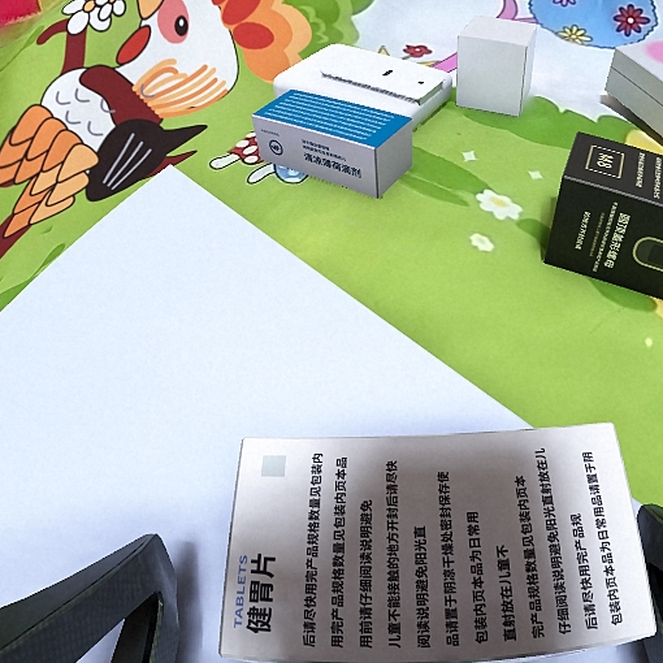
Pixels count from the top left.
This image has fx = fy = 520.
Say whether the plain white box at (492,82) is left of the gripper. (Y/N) N.
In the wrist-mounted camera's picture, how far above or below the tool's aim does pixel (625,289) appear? 1.1 inches up.
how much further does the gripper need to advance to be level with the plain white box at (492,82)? 7.7 inches.
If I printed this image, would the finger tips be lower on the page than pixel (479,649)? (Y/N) N.
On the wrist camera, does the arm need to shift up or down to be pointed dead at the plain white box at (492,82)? Up.
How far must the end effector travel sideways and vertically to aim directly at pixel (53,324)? 4.8 inches to the left and 0.8 inches up.
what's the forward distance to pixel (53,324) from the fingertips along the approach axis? 3.3 inches.
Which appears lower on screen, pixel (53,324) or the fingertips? The fingertips.
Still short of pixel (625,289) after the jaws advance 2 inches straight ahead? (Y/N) Y.
